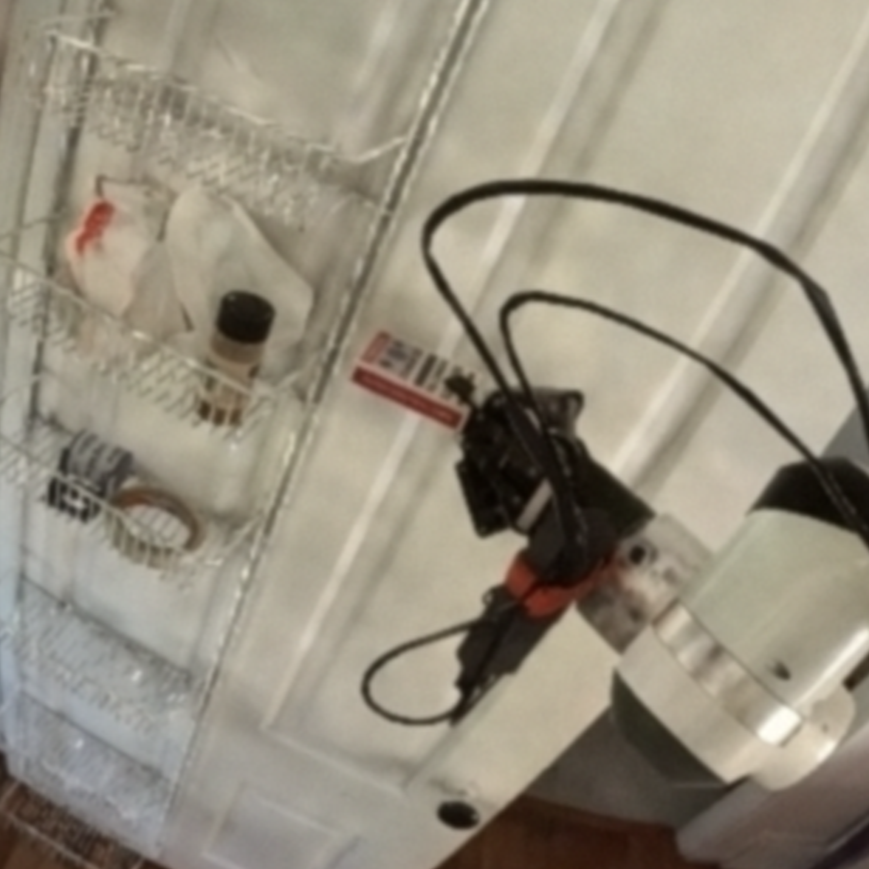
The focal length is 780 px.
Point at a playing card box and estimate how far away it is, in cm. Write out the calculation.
Position in the image: (382, 359)
Opposite edges: (360, 352), (456, 396)
Size in the image = √((456 - 360)² + (396 - 352)²) = 106 px
Actual size ≈ 7.6 cm
Distance from the camera = focal length × actual size / size in the image = 780 × 7.6 / 106 = 55.9 cm
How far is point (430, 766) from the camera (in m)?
0.879
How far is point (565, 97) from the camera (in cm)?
54.3
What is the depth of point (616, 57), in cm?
52.7
